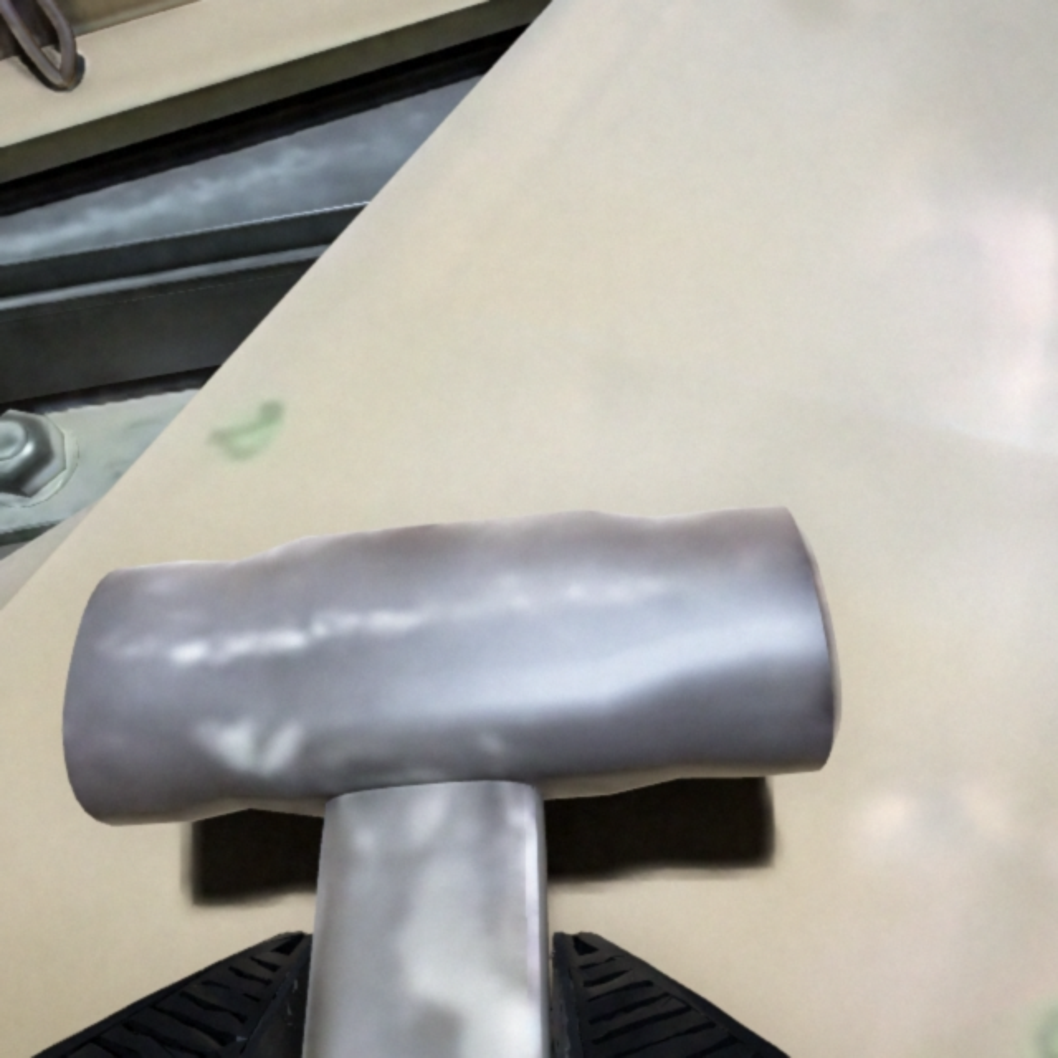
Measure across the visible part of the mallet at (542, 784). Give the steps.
Physical size: about 8.8 cm
Edges: (119, 826), (827, 757)
Size in pixels = sqrt((827 - 119)^2 + (826 - 757)^2) = 711 px
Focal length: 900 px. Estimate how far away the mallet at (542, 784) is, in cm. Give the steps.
Depth = focal length * physical size / size in pixels = 900 * 8.8 / 711 = 11.1 cm
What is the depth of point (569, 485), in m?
0.173
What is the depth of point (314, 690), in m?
0.104
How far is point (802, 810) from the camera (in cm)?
14.4
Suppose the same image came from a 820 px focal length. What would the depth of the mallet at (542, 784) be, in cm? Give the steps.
Depth = focal length * physical size / size in pixels = 820 * 8.8 / 711 = 10.1 cm
